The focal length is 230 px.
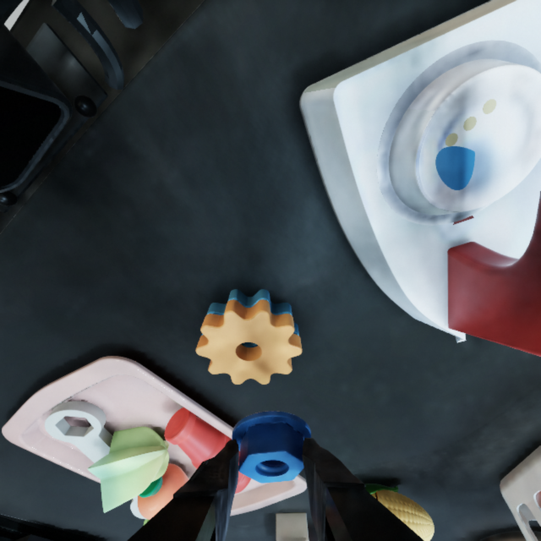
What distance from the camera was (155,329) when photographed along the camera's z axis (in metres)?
0.138

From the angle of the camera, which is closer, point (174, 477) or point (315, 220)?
point (315, 220)

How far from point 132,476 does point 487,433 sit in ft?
0.902

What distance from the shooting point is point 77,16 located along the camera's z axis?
0.064 meters

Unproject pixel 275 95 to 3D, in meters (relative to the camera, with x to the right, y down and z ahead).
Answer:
(0.002, -0.064, 0.085)

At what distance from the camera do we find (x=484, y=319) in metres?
0.078

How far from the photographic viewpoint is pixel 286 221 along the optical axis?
0.351 ft

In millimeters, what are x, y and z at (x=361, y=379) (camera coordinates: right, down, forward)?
(62, 75, 159)

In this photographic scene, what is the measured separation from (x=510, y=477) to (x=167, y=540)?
317 mm

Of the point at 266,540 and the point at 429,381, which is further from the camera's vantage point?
the point at 266,540

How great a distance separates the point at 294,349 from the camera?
118mm

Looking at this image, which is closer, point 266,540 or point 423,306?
point 423,306

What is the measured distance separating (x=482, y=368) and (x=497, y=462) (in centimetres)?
14.3

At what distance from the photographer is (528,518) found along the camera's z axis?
0.692 feet

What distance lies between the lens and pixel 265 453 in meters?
0.085

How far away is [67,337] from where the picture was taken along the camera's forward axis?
141mm

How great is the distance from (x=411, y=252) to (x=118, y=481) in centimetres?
23.1

